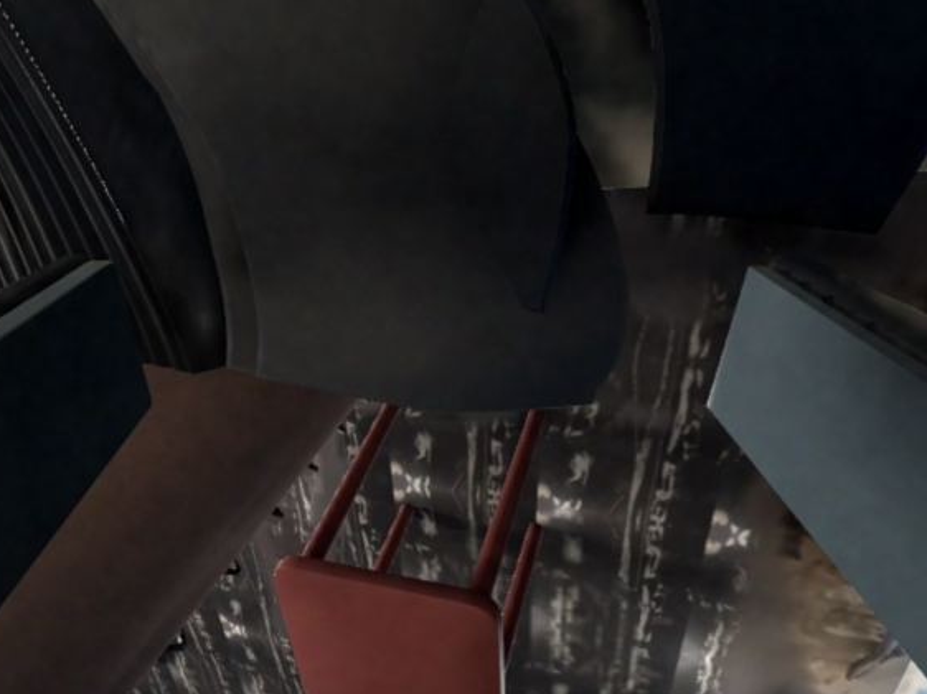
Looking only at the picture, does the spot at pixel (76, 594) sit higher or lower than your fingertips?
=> The spot at pixel (76, 594) is lower in the picture.
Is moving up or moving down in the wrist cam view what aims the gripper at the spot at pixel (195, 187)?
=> Head up to aim at the spot at pixel (195, 187).
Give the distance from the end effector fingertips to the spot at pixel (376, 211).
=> approx 4 centimetres
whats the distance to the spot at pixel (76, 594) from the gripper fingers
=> About 28 centimetres from the spot at pixel (76, 594).
